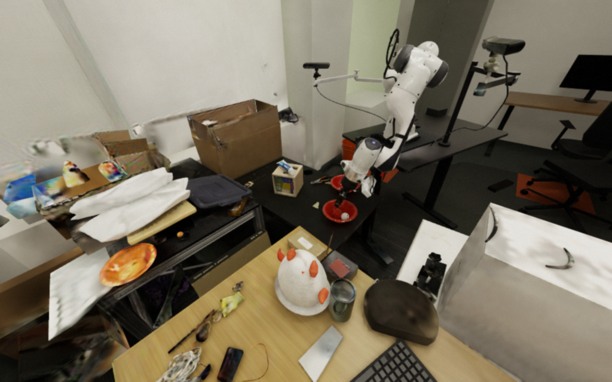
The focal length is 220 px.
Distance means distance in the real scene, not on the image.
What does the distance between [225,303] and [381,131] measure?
1441mm

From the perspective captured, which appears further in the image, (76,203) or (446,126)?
(446,126)

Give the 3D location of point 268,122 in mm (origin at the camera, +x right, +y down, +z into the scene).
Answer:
(-254, -458, 1451)

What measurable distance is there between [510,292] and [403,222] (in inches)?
63.74

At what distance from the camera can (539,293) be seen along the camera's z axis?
50.8 centimetres

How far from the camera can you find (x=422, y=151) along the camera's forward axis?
1.294 metres

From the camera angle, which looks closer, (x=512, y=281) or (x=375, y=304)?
(x=512, y=281)

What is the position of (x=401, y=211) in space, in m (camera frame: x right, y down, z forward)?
(0.990, 0.214, 2.249)

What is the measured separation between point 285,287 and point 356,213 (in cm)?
54.3

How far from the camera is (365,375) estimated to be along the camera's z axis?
0.573 metres

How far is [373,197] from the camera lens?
49.32 inches

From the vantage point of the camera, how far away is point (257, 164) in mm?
1542

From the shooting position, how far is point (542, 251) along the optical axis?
0.550 metres

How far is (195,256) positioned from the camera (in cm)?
185.4

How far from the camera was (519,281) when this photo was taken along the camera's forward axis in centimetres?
52.5

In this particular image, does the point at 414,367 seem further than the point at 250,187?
No

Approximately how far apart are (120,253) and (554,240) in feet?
4.601
